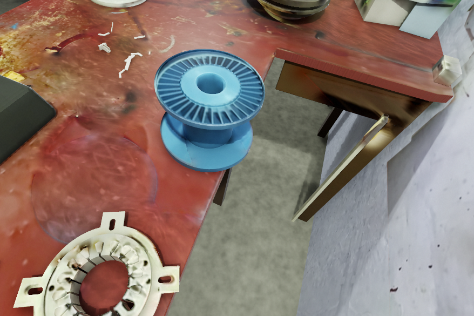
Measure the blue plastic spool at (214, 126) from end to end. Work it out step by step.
Physical size ≈ 16.3 cm
Edges: (204, 48), (220, 170)
Size in the image = √((220 − 204)² + (170 − 48)²) = 123 px
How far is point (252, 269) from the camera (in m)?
0.962
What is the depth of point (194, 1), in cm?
60.9
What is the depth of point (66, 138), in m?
0.349
